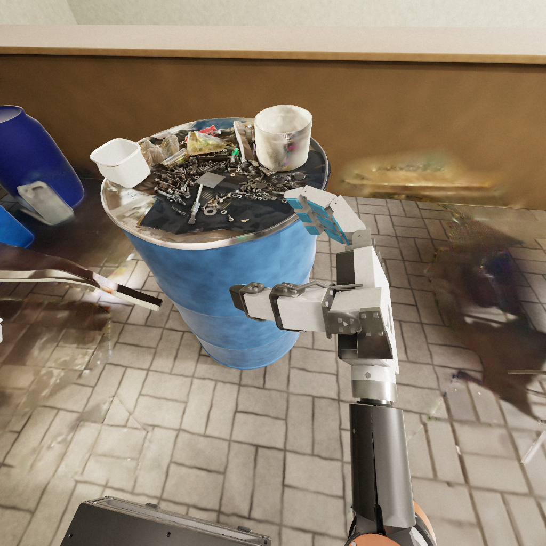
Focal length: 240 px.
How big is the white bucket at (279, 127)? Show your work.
Real span ≈ 13.4 cm
Opposite edges: (255, 137), (310, 137)
Span in the image = 310 − 255 = 55 px
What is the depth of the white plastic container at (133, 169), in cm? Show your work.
Real span ≈ 11.5 cm
Opposite edges: (103, 176), (140, 150)
Span in the image = √((140 − 103)² + (176 − 150)²) = 45 px
Depth = focal length × real span ÷ span in the image = 240 × 11.5 ÷ 45 = 61.3 cm
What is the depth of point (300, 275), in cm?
76.5
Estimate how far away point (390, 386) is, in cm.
22.2
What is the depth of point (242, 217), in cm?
53.3
